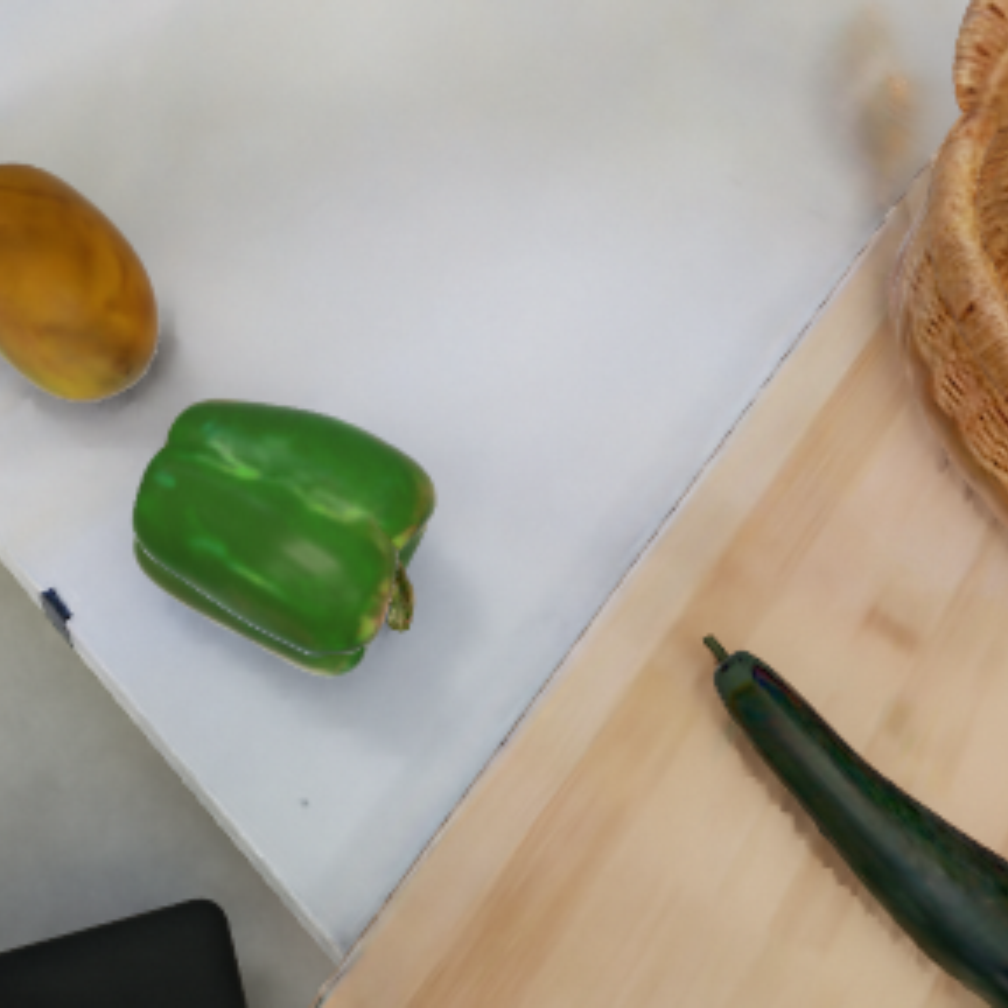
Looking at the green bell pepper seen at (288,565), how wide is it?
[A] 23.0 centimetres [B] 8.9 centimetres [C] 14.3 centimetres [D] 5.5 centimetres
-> [B] 8.9 centimetres
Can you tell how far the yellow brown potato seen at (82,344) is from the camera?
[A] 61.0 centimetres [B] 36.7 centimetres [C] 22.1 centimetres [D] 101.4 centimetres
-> [B] 36.7 centimetres
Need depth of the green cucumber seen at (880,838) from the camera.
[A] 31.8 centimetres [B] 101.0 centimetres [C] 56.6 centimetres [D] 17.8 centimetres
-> [A] 31.8 centimetres
